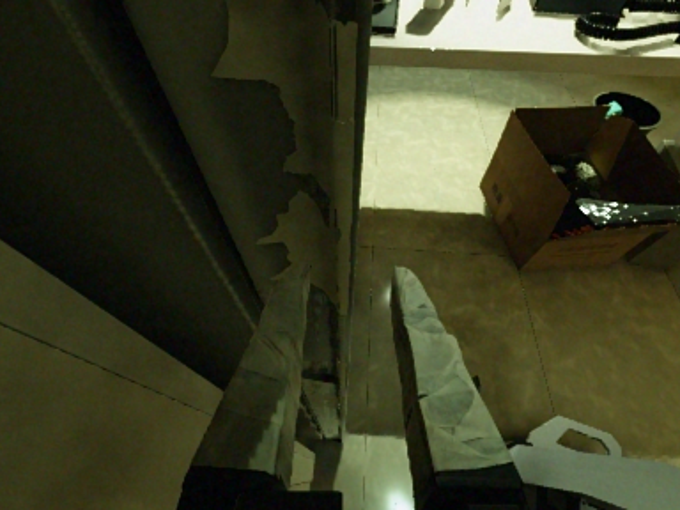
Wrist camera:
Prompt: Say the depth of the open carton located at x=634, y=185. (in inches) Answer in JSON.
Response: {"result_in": 47}

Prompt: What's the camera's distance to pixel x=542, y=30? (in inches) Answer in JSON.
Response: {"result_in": 27}

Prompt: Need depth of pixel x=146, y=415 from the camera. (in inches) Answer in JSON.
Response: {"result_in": 6}

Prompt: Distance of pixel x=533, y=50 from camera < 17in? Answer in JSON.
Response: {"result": false}

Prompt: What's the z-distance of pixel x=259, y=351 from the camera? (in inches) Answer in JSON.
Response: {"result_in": 3}

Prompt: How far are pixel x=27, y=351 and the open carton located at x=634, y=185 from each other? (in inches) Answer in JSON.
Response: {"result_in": 65}

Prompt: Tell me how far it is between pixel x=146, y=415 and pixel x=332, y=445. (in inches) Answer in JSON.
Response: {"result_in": 39}

